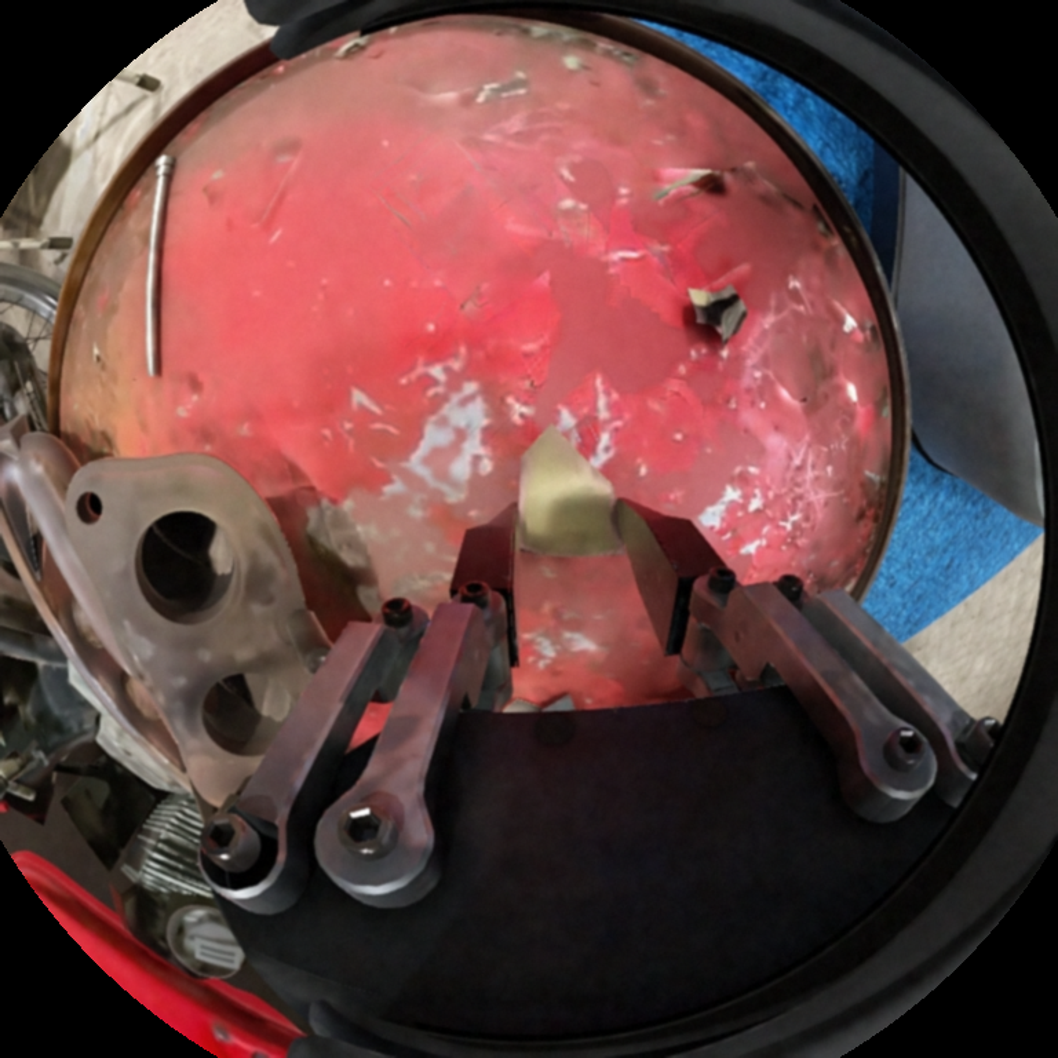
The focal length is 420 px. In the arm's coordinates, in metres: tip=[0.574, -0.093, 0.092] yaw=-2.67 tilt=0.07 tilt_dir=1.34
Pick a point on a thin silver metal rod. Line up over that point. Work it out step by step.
Thin silver metal rod: at (152, 305)
Going straight down, the gripper lands at: (562, 464)
Gap right in the image ≈ -0.196 m
Gap up in the image ≈ 0.103 m
Image right, in the arm's axes = (cos(yaw), sin(yaw)) = (cos(-2.67), sin(-2.67)) = (-0.891, -0.454)
Image up, in the arm's axes = (-sin(yaw), cos(yaw)) = (0.454, -0.891)
Move = gap right * image right + gap up * image up = -0.196 * (-0.891, -0.454) + 0.103 * (0.454, -0.891) = (0.221, -0.003) m
New position = tip + move = (0.574, -0.093) + (0.221, -0.003) = (0.795, -0.096) m
Length of the move = sqrt(0.221^2 + (-0.003)^2) = 0.221 m
Lined up before the move (within 0.02 m)? 0.221 >= 0.02, so no
